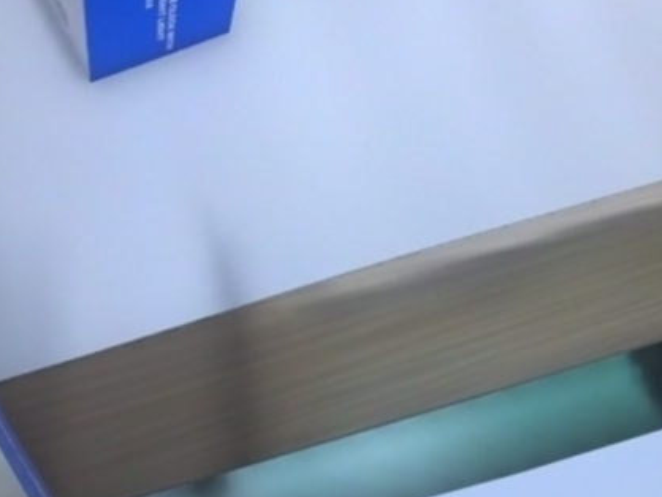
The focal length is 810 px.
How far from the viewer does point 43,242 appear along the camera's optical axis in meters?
0.326

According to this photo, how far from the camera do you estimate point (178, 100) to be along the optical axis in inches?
14.22

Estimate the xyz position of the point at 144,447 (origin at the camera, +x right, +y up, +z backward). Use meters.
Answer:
(-0.071, -0.075, -0.317)

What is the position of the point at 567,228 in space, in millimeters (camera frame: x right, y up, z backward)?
(112, 11, -392)

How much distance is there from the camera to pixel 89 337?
0.318 metres

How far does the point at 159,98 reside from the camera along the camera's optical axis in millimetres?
359

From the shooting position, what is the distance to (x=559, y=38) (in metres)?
0.423

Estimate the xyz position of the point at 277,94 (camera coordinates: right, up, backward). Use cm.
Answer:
(-2.5, 7.3, -37.4)

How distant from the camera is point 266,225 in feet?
1.152

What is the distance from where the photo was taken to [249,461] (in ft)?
1.066

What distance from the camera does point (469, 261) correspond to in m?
0.375

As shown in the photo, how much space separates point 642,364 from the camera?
48.3cm
